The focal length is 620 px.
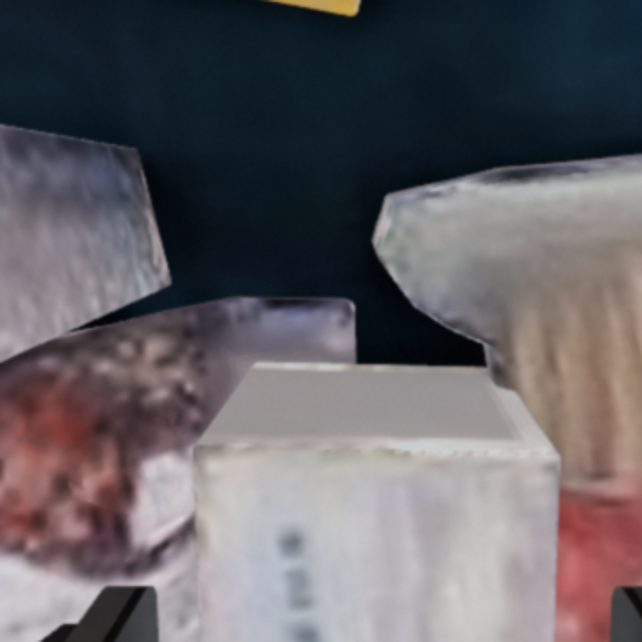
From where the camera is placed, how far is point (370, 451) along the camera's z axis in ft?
0.307

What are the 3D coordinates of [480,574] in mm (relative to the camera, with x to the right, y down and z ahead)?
(24, 38, 96)

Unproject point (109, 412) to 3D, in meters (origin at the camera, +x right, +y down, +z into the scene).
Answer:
(-0.044, 0.018, 0.137)

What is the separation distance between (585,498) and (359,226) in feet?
0.228

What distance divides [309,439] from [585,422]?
5.2 cm

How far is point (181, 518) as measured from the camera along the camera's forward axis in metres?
0.145

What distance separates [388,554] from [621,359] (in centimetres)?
5.4

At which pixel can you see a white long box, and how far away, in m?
(363, 531), 0.096 m

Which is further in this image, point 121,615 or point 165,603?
point 165,603

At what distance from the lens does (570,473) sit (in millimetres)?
116

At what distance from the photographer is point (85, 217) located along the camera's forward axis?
10.5 centimetres

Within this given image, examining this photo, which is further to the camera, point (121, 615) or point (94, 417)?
point (94, 417)

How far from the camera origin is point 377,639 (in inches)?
3.91

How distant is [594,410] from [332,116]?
0.078 m

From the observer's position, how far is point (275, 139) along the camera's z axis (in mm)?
130

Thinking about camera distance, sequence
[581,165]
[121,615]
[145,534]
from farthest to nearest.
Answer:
1. [145,534]
2. [581,165]
3. [121,615]

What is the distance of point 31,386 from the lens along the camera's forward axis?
135mm

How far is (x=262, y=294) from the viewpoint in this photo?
137 millimetres
